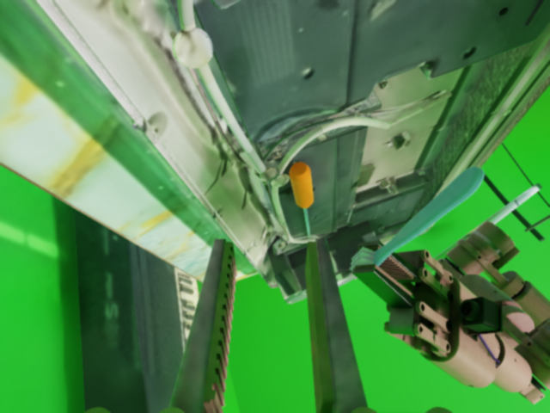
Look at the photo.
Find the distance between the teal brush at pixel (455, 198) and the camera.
about 0.173 metres
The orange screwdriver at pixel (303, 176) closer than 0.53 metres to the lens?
yes
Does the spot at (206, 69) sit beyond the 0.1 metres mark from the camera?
yes
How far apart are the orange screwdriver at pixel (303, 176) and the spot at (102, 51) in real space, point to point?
about 0.218 metres
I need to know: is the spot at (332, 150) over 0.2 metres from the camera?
yes
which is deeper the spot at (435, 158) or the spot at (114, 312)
the spot at (114, 312)
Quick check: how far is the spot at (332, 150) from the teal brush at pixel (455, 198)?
about 0.202 metres
